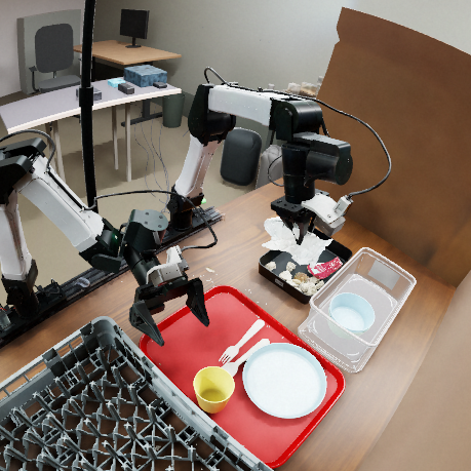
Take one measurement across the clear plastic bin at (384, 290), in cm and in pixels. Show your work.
Physical size ≈ 18.9 cm
Opposite edges: (327, 281), (390, 323)
Size in pixels = √((390 − 327)² + (323 − 281)²) = 76 px
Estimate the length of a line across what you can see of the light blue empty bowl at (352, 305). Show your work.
Physical size ≈ 12.1 cm
Opposite edges: (332, 298), (372, 325)
Size in pixels = √((372 − 332)² + (325 − 298)²) = 48 px
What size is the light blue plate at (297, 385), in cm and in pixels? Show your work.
Physical size ≈ 18.3 cm
Opposite edges: (243, 380), (326, 380)
Size in pixels = 326 − 243 = 83 px
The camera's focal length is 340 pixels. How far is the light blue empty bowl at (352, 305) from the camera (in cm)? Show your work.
Depth = focal length × physical size / size in pixels = 340 × 12.1 / 48 = 85.7 cm
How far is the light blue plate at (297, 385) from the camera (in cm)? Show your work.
Depth = focal length × physical size / size in pixels = 340 × 18.3 / 83 = 75.0 cm
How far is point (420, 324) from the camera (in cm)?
93.9
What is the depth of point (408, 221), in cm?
111.6
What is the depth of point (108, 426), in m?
0.566
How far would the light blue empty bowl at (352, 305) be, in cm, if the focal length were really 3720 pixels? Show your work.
Depth = focal length × physical size / size in pixels = 3720 × 12.1 / 48 = 937.8 cm
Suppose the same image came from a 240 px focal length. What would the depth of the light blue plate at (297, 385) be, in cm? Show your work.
Depth = focal length × physical size / size in pixels = 240 × 18.3 / 83 = 52.9 cm
